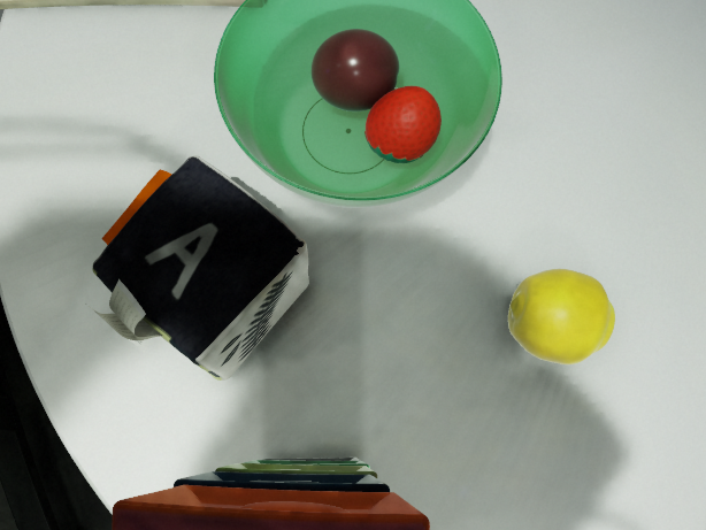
Prompt: Which has more distance from the camera: the yellow lemon located at x=552, y=324 or the point at x=658, y=28?
Response: point at x=658, y=28

Prompt: Find the depth of the point at x=669, y=198. Measure in centimetres. Leave out the unit.
Response: 41.4

Prompt: Seen from the camera, which is farther off, the black white cube located at x=179, y=268 or the toy plum located at x=339, y=73?
Response: toy plum

Prompt: From where the camera sits, does the point at x=296, y=245 lie nearer than the point at x=689, y=221?
Response: Yes

Prompt: need distance the yellow lemon located at x=552, y=324 to the toy plum located at x=339, y=73
Measure in centimetres. Leave out the unit.
Response: 18.3

Prompt: Give me the range from the camera to the point at x=616, y=254. Measure in centimetres. Leave out the unit.
Response: 40.2

Prompt: Can you tell how far the point at x=269, y=448 is from the camera (centimetres)? Leave out the unit.
Response: 36.4

